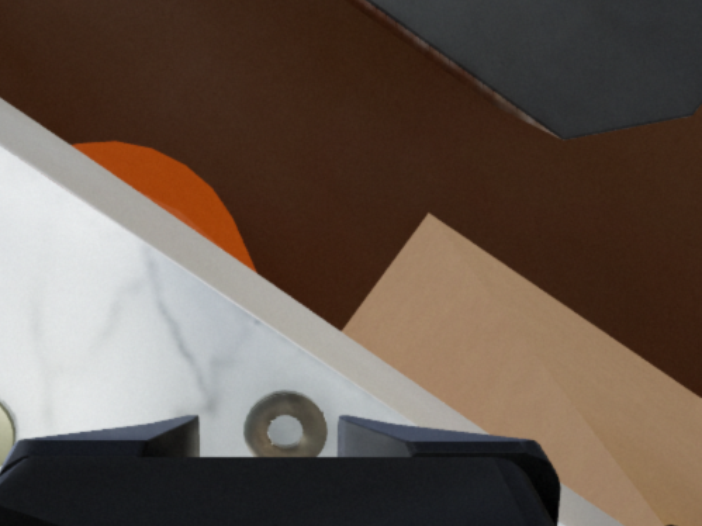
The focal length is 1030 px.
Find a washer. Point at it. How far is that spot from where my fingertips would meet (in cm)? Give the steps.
Where the fingertips would meet: pixel (268, 446), depth ≈ 21.6 cm
Washer: pixel (311, 421), depth ≈ 22.1 cm
Forward = object depth - fingertip depth = 22.1 - 21.6 = 0.5 cm
Right of the fingertips ≈ 0.9 cm
Down from the fingertips ≈ -0.4 cm
Distance = sqrt(forward^2 + right^2 + down^2) = sqrt(0.5^2 + 0.9^2 + (-0.4)^2) = 1.1 cm
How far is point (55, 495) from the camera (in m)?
0.129
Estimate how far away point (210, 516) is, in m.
0.127
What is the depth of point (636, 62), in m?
0.683
